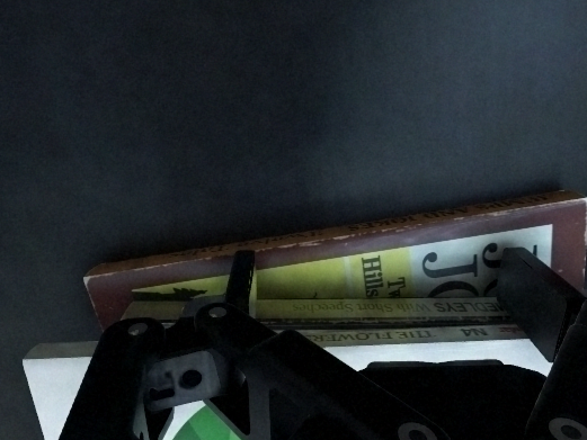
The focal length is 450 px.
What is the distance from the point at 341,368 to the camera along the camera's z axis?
86 mm

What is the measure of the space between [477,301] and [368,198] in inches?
2.11

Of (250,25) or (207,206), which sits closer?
(250,25)

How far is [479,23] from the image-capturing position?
14.9 centimetres

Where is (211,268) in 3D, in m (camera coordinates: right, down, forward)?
(-0.029, 0.017, 0.161)

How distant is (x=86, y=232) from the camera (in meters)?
0.173

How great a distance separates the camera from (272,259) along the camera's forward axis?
0.527ft

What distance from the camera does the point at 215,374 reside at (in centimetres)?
11.1

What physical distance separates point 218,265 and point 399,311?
0.066 metres

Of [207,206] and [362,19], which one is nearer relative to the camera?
[362,19]

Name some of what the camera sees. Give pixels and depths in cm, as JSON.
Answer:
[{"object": "book", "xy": [428, 314], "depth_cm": 15.4}]

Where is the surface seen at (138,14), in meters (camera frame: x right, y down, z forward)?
(-0.050, -0.067, 0.147)

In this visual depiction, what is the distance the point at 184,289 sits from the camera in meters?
0.164

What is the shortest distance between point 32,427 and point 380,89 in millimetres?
211

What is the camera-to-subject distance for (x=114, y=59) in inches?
5.96

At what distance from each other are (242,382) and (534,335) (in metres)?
0.090

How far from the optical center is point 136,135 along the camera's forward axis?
0.526 feet
